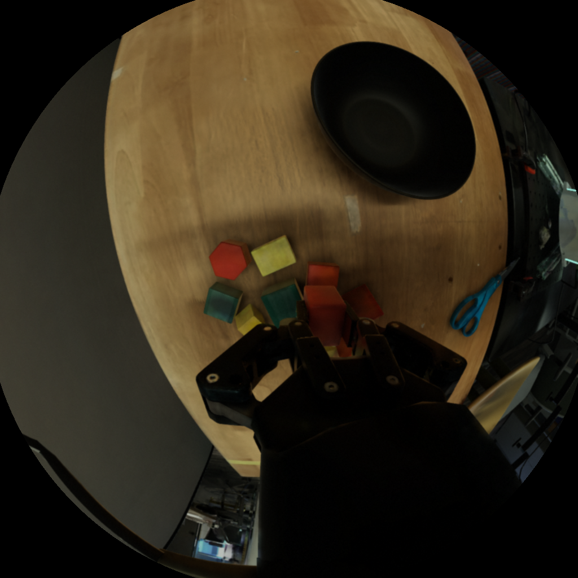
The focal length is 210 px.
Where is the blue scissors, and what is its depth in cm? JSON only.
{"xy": [490, 287], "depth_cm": 22.4}
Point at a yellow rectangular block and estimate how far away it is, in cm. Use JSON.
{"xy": [280, 249], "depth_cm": 20.0}
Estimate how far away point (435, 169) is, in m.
0.164
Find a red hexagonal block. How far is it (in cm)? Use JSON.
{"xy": [233, 251], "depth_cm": 19.2}
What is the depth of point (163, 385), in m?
0.616
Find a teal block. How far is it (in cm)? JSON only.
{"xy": [223, 295], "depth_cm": 21.0}
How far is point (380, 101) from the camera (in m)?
0.155
